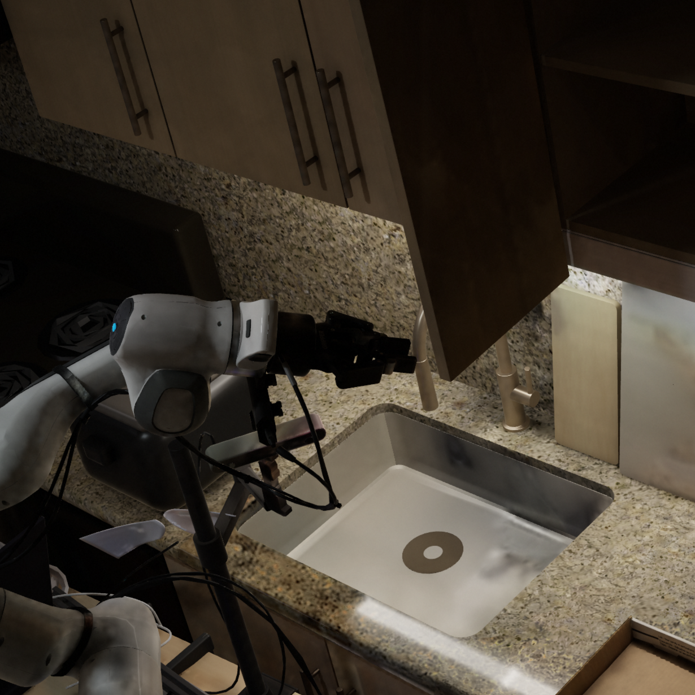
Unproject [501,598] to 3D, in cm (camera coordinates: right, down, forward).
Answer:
(26.1, 42.6, 303.6)

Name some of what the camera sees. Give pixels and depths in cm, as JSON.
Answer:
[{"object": "dark brown wooden panel", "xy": [459, 50], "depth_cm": 215.5}]

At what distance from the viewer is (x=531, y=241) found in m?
2.37

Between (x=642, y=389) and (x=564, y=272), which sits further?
(x=642, y=389)

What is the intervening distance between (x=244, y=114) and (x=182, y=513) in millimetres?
637

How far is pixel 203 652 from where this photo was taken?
296.6cm

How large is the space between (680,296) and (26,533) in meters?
0.90

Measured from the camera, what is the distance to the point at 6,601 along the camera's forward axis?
231.2 centimetres

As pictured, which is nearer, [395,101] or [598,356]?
[395,101]

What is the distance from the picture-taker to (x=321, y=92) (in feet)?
8.41

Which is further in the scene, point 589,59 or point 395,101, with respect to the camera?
point 589,59

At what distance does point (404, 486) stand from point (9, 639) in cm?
117.8

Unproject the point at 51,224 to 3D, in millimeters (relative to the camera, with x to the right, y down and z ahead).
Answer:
(-646, -269, 3908)

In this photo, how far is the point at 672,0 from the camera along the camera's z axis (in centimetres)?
234.8

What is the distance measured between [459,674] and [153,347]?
904mm

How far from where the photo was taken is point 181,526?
2.87 metres

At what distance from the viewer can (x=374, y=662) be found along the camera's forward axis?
109.80 inches

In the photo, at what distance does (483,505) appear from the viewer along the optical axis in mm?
3241
